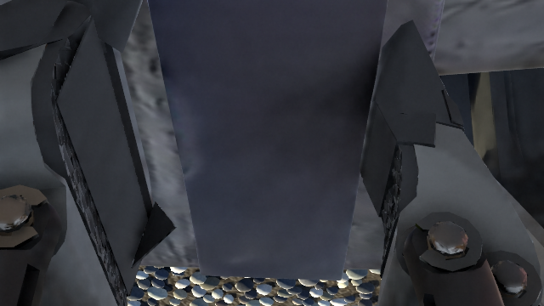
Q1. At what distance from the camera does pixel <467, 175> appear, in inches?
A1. 4.0 in.

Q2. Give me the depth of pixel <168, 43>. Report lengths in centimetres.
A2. 12.0 cm.

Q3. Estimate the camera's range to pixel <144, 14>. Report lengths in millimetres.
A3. 188 mm.

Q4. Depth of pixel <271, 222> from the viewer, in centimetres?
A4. 16.7 cm.

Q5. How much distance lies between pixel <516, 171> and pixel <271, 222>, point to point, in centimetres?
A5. 68.6 cm.

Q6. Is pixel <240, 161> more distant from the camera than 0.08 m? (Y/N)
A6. Y.

